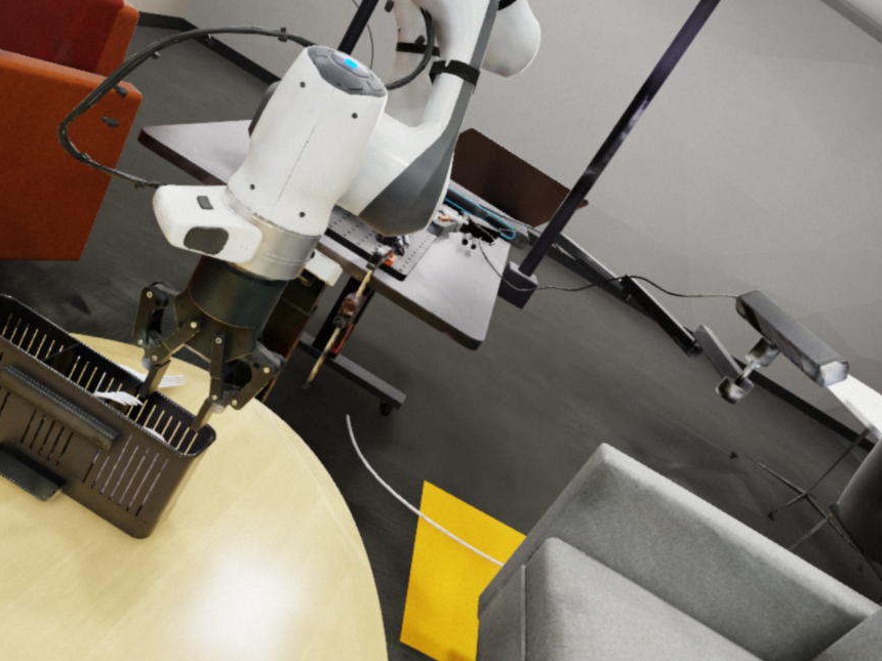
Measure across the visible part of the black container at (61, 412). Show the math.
Real span ≈ 10.7 cm
Endpoints: (36, 452), (99, 353)
Apparent span = √((99 − 36)² + (452 − 353)²) = 117 px
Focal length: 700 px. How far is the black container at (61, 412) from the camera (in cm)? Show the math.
Depth = focal length × real span / apparent span = 700 × 10.7 / 117 = 64.0 cm
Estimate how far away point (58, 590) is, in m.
0.590
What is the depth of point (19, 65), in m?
1.332
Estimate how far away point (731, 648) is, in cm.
135.4
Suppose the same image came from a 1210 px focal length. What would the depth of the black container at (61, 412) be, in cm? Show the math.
Depth = focal length × real span / apparent span = 1210 × 10.7 / 117 = 110.7 cm
